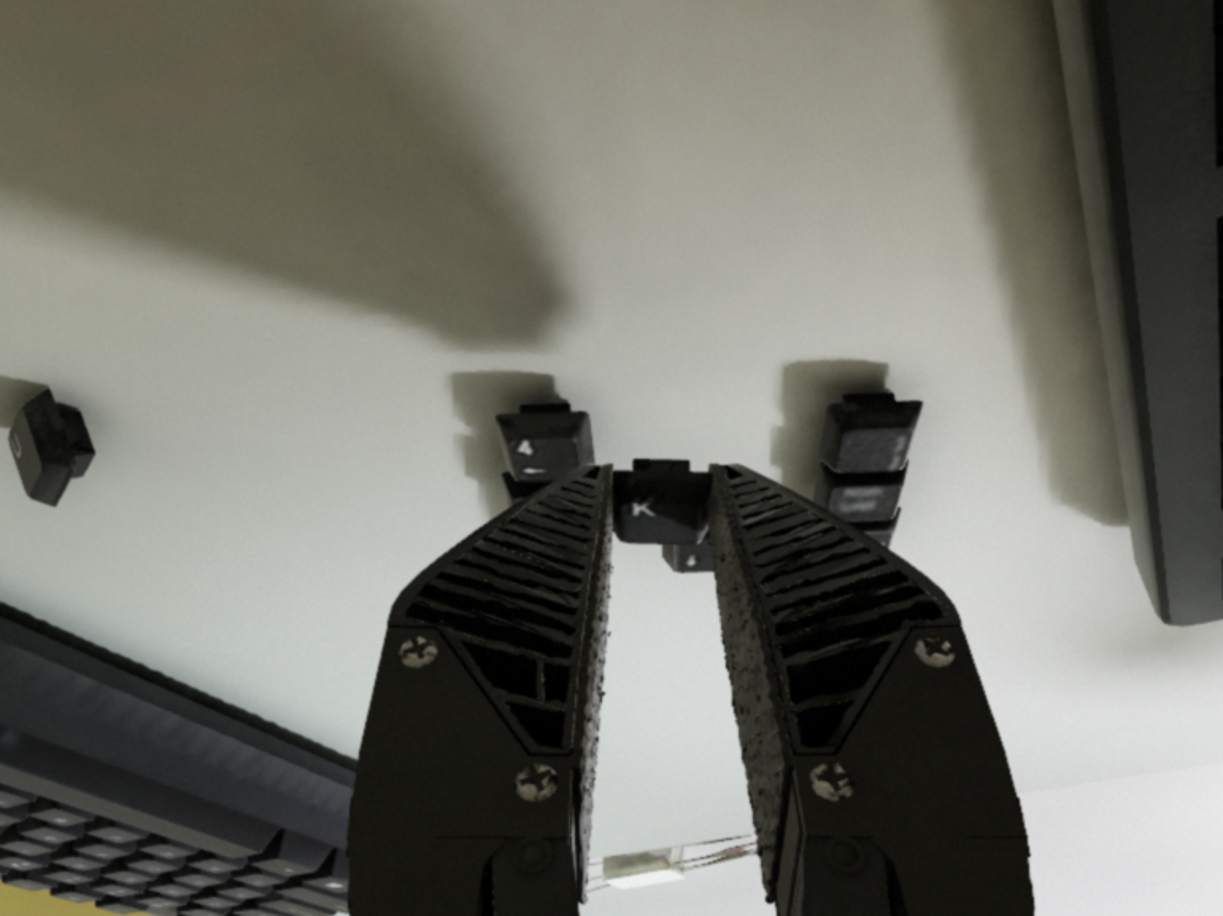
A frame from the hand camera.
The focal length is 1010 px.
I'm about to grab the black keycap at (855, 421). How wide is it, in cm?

1.7 cm

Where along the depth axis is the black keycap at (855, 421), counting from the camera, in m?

0.187 m

